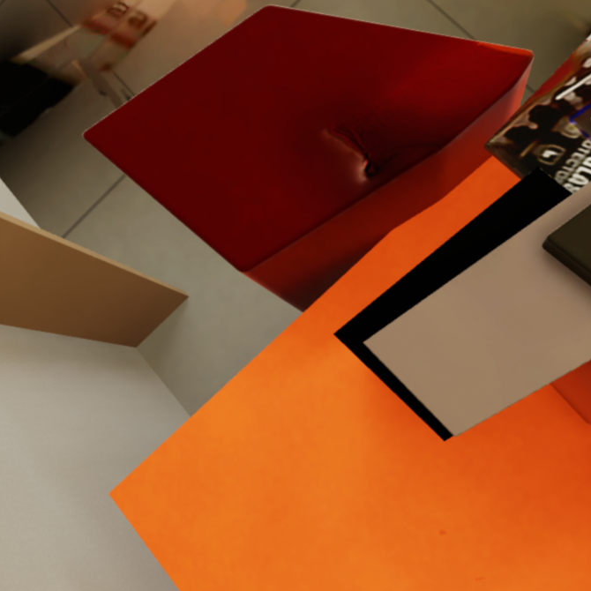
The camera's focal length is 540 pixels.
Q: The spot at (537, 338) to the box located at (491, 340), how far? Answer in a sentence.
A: The distance is about 1.9 cm.
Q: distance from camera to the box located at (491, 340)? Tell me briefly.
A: 23.3 cm from the camera.
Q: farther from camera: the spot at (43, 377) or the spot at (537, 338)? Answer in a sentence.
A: The spot at (43, 377) is more distant.
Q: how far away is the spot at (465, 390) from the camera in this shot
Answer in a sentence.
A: It's about 23.1 cm away.
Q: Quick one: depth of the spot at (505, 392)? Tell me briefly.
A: 22.7 cm or so.
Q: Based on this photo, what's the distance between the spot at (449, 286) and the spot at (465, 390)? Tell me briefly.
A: approx 4.7 cm
